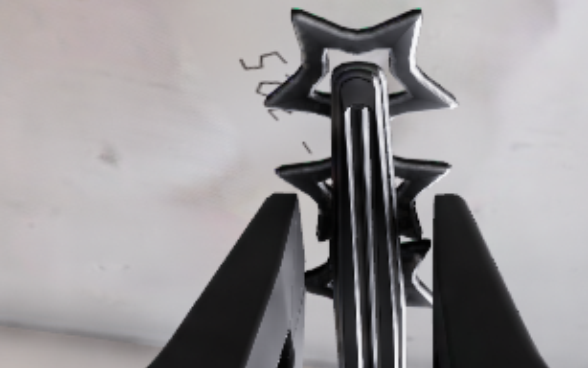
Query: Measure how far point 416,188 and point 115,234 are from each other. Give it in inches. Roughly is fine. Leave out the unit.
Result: 5
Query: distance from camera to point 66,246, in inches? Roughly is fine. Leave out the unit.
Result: 9
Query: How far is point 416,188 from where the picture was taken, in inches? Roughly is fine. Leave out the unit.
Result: 5
